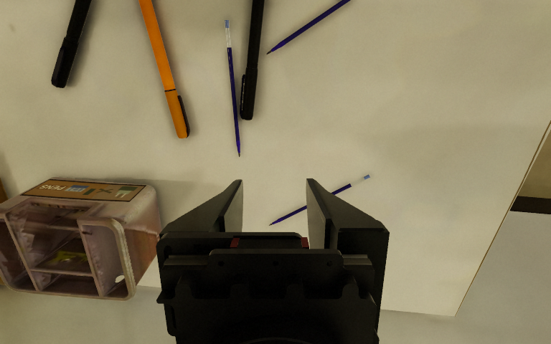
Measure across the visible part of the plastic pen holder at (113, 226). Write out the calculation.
Real span: about 12.6 cm
Opposite edges: (74, 297), (84, 180)
Apparent span = sqrt((84 - 74)^2 + (297 - 180)^2) = 117 px
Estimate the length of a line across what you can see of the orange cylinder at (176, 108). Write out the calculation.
Real span: about 4.9 cm
Opposite edges: (171, 89), (185, 138)
Apparent span = sqrt((185 - 171)^2 + (138 - 89)^2) = 51 px
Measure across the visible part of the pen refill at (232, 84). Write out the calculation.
Real span: about 13.1 cm
Opposite edges: (226, 20), (239, 156)
Apparent span = sqrt((239 - 226)^2 + (156 - 20)^2) = 137 px
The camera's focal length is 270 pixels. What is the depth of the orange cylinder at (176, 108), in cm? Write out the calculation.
Depth = focal length * real span / apparent span = 270 * 4.9 / 51 = 25.9 cm
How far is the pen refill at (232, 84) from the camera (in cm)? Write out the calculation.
Depth = focal length * real span / apparent span = 270 * 13.1 / 137 = 25.8 cm
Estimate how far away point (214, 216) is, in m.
0.132
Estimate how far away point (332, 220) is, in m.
0.127
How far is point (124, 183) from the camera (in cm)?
31.9
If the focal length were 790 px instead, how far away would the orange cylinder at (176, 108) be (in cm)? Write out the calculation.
Depth = focal length * real span / apparent span = 790 * 4.9 / 51 = 75.9 cm
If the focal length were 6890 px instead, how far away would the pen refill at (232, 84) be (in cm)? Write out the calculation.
Depth = focal length * real span / apparent span = 6890 * 13.1 / 137 = 658.8 cm
